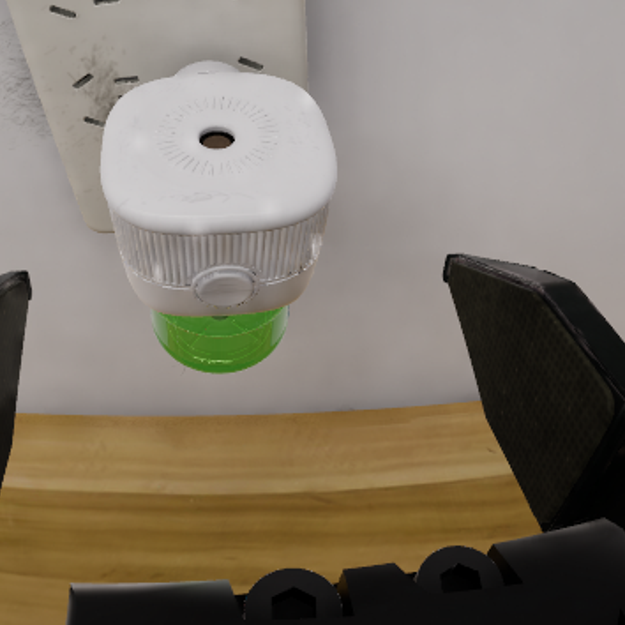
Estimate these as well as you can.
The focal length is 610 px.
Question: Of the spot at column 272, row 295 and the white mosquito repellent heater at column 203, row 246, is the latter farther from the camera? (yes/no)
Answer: No.

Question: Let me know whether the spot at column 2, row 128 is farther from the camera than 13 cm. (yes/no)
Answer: Yes.

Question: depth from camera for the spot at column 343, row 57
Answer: 20.7 cm.

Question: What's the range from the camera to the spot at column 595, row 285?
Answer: 33.4 cm.

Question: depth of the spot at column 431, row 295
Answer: 32.3 cm.

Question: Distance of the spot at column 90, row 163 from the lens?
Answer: 19.5 cm.

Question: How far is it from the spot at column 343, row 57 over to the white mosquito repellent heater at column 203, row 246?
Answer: 11.6 cm.

